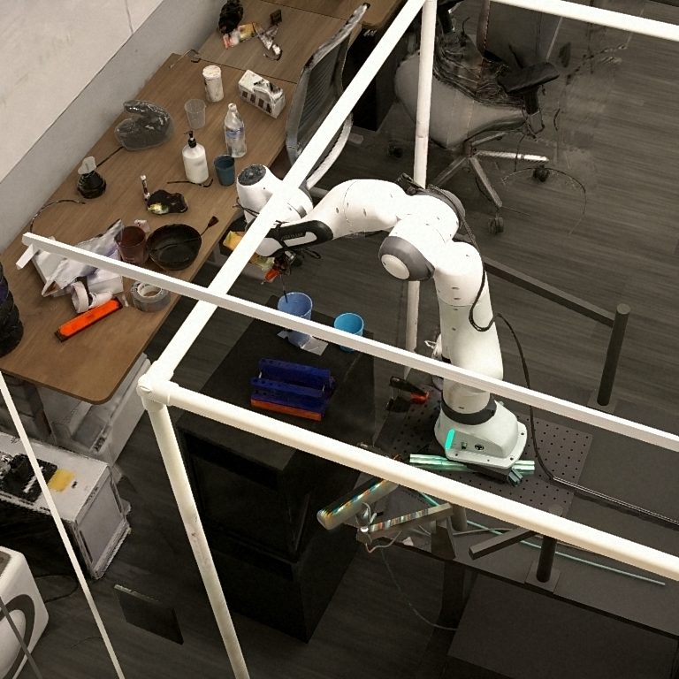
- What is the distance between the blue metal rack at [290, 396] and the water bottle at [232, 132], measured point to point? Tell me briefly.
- Just about 4 feet.
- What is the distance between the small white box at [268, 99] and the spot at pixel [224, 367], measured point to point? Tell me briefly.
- Just about 4 feet.
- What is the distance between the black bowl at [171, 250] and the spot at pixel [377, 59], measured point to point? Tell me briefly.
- Just about 5 feet.
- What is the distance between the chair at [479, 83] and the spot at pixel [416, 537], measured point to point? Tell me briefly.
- Just about 8 feet.
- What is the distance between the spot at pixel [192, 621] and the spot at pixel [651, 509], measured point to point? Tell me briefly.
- Just about 5 feet.
